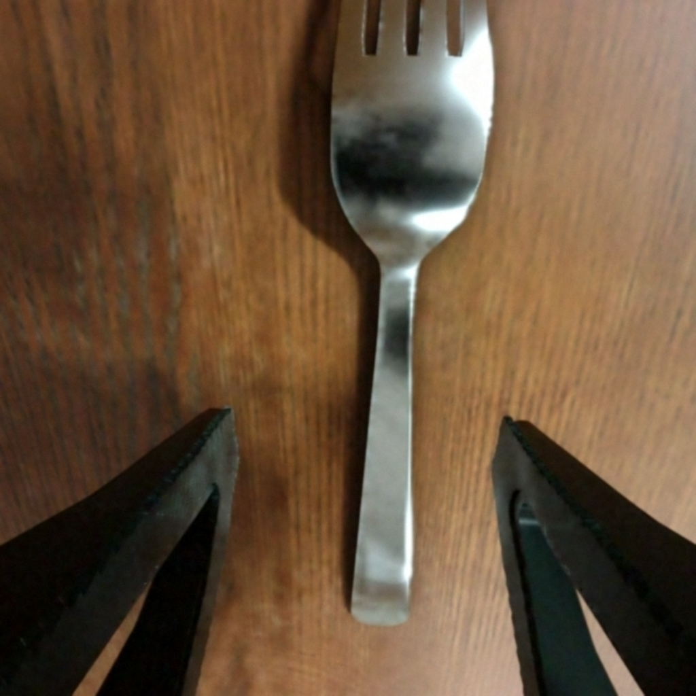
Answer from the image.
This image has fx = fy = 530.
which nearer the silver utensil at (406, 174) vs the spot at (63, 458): The silver utensil at (406, 174)
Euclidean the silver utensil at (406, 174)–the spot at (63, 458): 12.1 cm
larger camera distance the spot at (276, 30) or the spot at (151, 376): The spot at (151, 376)
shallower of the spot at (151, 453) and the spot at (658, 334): The spot at (151, 453)
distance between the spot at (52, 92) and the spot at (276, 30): 4.7 cm
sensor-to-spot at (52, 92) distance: 10.6 cm
